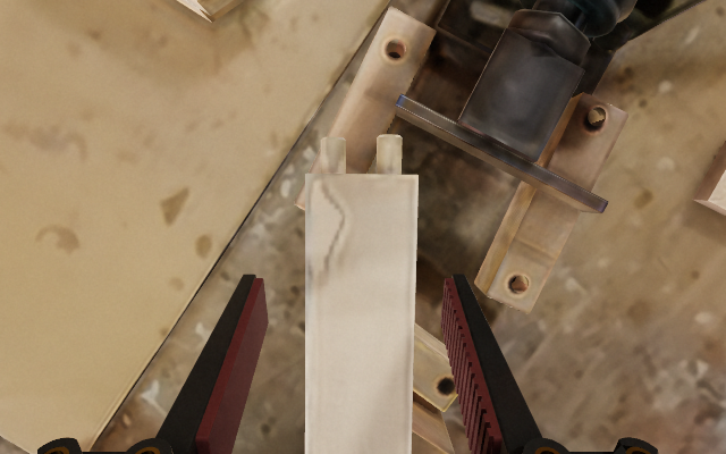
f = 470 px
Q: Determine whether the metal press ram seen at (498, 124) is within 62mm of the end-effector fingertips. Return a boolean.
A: False
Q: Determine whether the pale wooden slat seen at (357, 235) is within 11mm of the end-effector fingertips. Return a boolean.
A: False
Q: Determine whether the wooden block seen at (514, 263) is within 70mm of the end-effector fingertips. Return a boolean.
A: False
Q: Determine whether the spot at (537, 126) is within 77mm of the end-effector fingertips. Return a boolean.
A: False
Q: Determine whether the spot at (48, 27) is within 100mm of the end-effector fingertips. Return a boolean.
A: False
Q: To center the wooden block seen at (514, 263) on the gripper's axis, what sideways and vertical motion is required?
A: Right by 79mm, down by 18mm
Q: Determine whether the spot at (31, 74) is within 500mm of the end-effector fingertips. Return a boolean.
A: True
